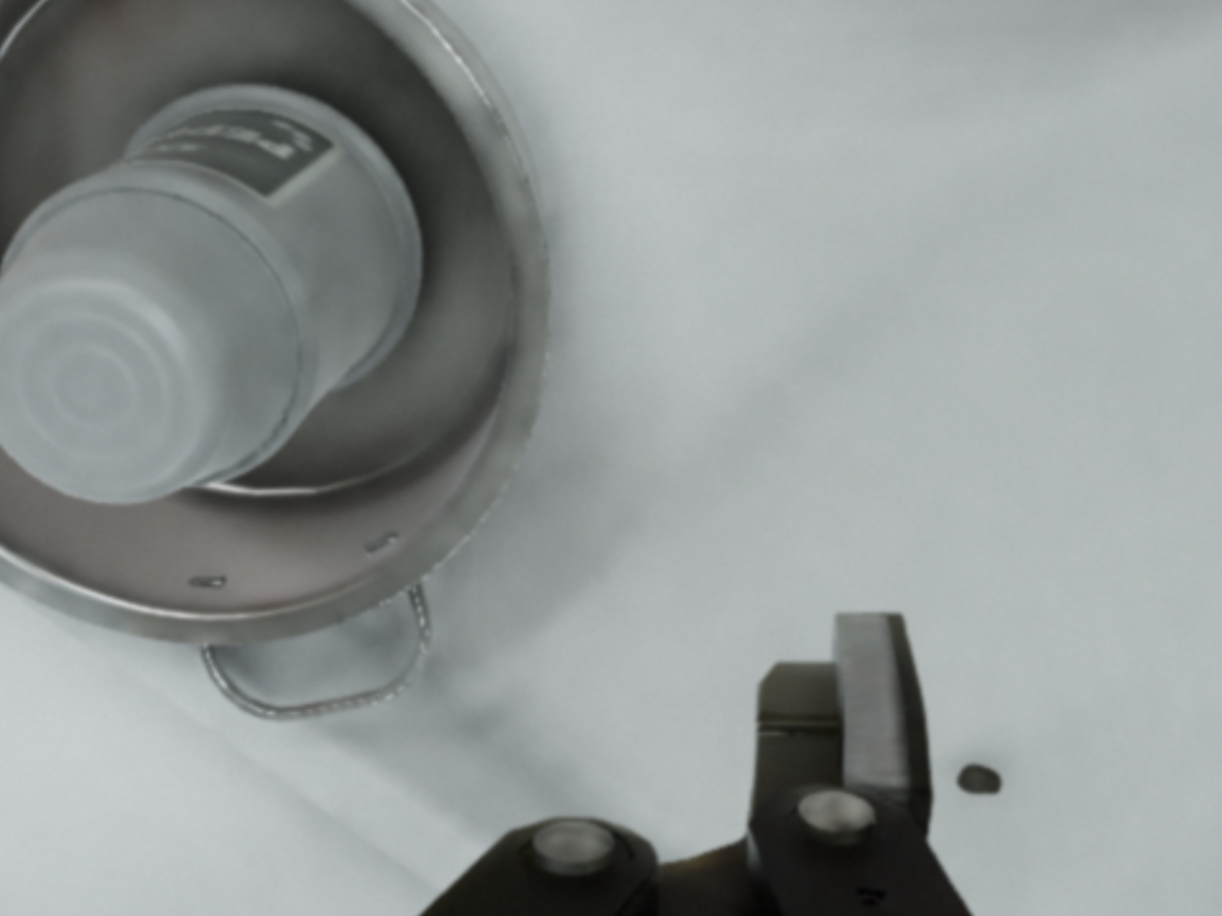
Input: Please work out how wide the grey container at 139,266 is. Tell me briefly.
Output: About 37 mm, judging by the image.
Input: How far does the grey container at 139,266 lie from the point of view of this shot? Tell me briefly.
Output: 192 mm from the camera.
